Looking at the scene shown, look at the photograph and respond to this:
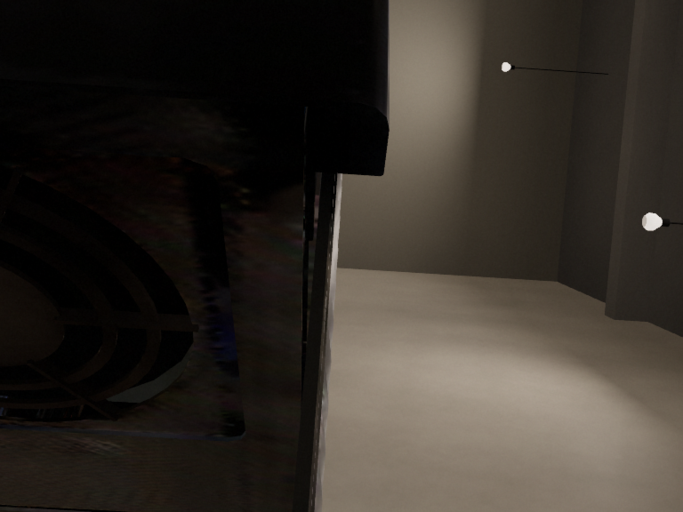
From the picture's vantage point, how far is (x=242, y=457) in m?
0.16

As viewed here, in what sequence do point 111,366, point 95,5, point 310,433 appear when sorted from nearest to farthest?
point 310,433, point 95,5, point 111,366

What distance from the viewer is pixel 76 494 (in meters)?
0.18

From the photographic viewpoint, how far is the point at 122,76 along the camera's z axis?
85 mm

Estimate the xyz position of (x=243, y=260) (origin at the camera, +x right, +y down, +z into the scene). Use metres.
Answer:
(-0.014, 0.001, 0.109)

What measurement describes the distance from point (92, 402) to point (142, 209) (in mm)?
58

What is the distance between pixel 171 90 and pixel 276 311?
4.5 cm

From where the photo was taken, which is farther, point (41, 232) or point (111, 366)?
point (111, 366)

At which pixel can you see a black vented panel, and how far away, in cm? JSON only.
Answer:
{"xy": [316, 436], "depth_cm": 6.9}

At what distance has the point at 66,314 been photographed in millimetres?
124

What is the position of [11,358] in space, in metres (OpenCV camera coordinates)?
(-0.059, 0.018, 0.135)

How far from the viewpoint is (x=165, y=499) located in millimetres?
180

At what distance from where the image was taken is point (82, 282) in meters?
0.12

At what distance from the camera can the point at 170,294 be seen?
12.7 centimetres

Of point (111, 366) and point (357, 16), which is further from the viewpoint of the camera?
point (111, 366)

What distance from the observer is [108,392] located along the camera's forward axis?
0.468 ft
